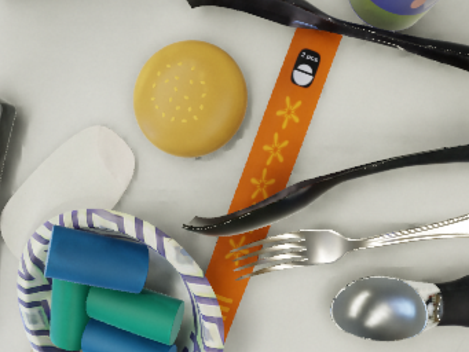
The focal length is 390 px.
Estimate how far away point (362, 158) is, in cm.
23.7
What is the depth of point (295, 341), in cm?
26.1
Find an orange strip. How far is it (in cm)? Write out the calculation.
Position in the image: (288, 120)
Opposite edges: (262, 116), (306, 132)
Apparent span = sqrt((306 - 262)**2 + (132 - 116)**2) = 47 px
Actual span ~ 2.8 cm
Distance from the camera = focal length * actual span / apparent span = 390 * 2.8 / 47 = 23.2 cm
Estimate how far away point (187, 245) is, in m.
0.25
